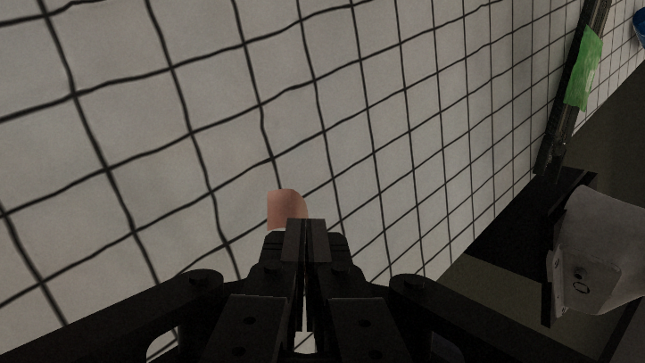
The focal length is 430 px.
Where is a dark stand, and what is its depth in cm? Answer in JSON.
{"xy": [601, 6], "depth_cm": 57.3}
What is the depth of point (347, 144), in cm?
32.4
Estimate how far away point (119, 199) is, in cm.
22.1
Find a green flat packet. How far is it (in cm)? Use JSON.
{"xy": [591, 58], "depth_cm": 57.1}
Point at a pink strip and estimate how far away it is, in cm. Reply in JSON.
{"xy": [276, 214], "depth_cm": 19.7}
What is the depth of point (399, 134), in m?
0.36
